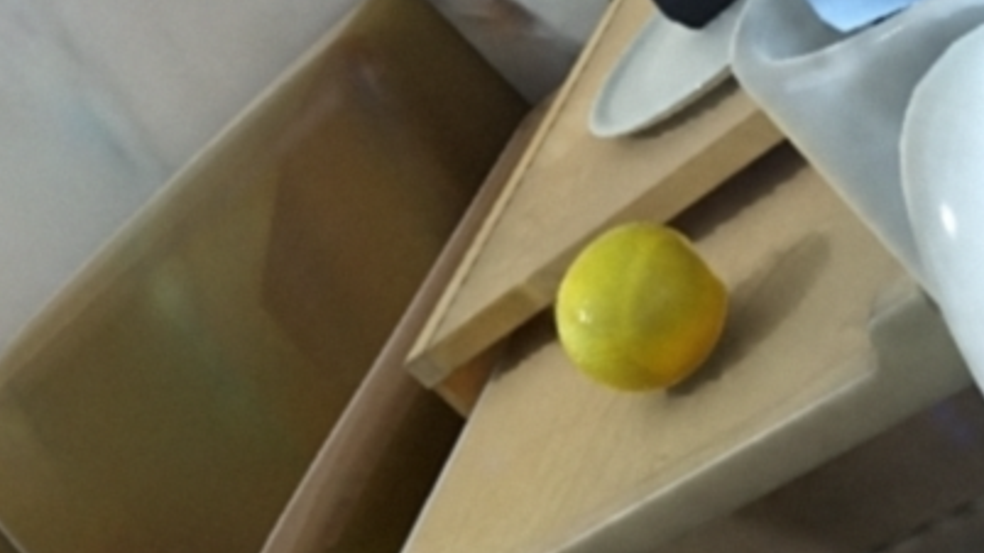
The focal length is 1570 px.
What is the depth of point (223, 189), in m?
1.35
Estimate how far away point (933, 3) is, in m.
0.15
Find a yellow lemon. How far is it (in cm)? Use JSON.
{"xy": [652, 338], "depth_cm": 62.3}
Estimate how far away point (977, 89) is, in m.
0.13
